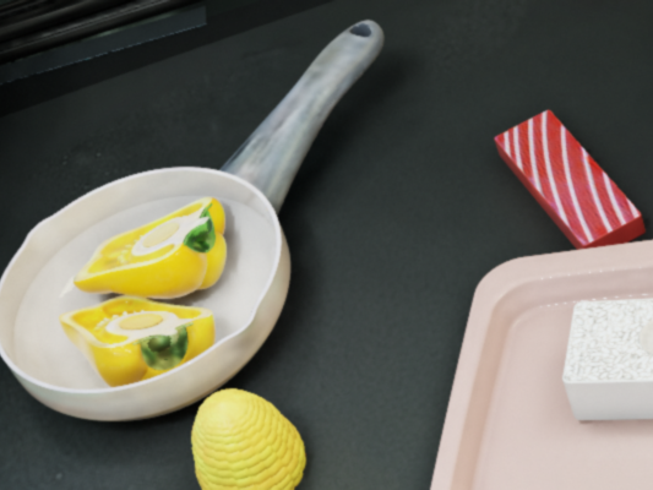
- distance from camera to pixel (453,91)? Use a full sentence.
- The depth at pixel (453,91) is 78.8 cm.
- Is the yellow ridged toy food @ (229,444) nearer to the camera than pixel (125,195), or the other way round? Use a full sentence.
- Comparing pixel (125,195) and the yellow ridged toy food @ (229,444), the smaller distance from the camera belongs to the yellow ridged toy food @ (229,444).
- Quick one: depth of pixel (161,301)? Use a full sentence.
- The estimated depth of pixel (161,301) from the camera is 74.6 cm.
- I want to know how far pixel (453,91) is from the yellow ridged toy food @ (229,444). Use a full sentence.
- As the crow flies, pixel (453,91) to the yellow ridged toy food @ (229,444) is 21.2 cm.
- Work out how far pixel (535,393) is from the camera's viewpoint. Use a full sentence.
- The estimated depth of pixel (535,393) from the camera is 65.7 cm.
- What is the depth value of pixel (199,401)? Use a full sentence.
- From the viewpoint of this photo, pixel (199,401) is 70.6 cm away.
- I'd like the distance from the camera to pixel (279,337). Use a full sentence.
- The camera is separated from pixel (279,337) by 71.7 cm.
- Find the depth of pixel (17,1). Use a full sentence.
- Along the camera's viewing axis, pixel (17,1) is 89.7 cm out.
